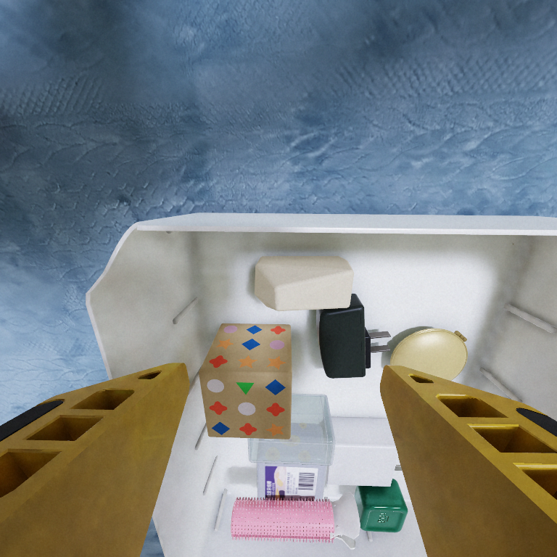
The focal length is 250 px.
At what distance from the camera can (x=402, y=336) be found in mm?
197

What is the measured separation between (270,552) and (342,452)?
0.134 m

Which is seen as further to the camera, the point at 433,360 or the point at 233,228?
the point at 433,360

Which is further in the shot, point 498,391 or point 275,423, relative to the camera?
point 498,391

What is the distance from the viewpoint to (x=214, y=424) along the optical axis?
0.161 metres

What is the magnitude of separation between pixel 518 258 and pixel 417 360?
9.8cm

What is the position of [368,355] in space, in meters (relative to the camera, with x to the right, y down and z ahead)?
(0.066, 0.056, 0.180)

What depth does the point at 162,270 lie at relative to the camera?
0.470ft

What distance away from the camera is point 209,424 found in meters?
0.161

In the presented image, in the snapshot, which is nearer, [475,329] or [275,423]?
[275,423]

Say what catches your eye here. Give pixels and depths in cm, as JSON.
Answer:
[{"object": "brown patterned cube", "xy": [251, 392], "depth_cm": 15.0}, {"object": "pink roller", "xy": [290, 518], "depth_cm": 20.3}, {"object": "black power adapter", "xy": [345, 351], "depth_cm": 17.6}, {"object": "beige block", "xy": [270, 286], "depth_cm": 14.0}]

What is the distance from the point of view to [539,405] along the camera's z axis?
0.160 meters

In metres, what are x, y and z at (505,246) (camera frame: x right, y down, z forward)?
(0.155, -0.022, 0.168)

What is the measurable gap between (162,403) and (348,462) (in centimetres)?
20.2

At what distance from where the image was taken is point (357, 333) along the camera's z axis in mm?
170

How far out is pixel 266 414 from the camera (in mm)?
156

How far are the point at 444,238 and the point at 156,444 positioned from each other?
0.193 metres

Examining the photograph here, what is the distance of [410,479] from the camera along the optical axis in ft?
0.242
